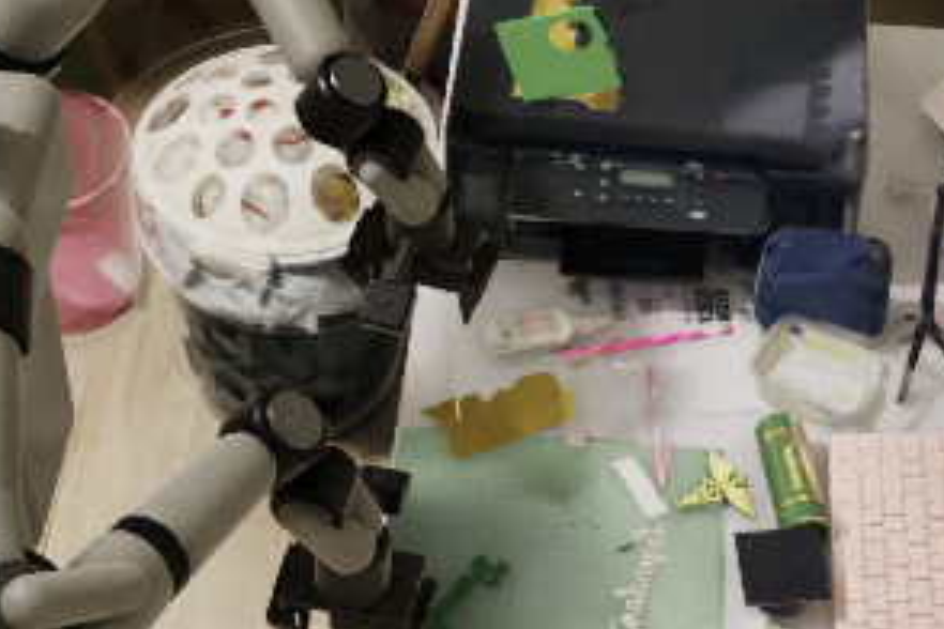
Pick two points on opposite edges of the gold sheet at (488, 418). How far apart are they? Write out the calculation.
Actual size ≈ 11.5 cm
Opposite edges: (445, 433), (558, 395)
Apparent size = √((558 − 445)² + (433 − 395)²) = 119 px
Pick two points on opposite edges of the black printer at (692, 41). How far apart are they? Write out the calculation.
Actual size ≈ 39.5 cm
Opposite edges: (462, 23), (866, 55)
Apparent size = √((866 − 462)² + (55 − 23)²) = 405 px
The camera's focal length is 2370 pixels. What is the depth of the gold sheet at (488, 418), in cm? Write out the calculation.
Distance from the camera = focal length × actual size / apparent size = 2370 × 11.5 / 119 = 229.0 cm
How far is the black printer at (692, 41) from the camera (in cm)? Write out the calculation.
Distance from the camera = focal length × actual size / apparent size = 2370 × 39.5 / 405 = 231.1 cm
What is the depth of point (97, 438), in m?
3.116
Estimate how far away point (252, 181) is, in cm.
281.8
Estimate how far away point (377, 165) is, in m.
1.980
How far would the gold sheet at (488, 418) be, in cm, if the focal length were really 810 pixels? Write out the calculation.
Distance from the camera = focal length × actual size / apparent size = 810 × 11.5 / 119 = 78.3 cm
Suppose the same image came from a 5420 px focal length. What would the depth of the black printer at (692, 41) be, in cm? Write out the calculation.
Distance from the camera = focal length × actual size / apparent size = 5420 × 39.5 / 405 = 528.6 cm
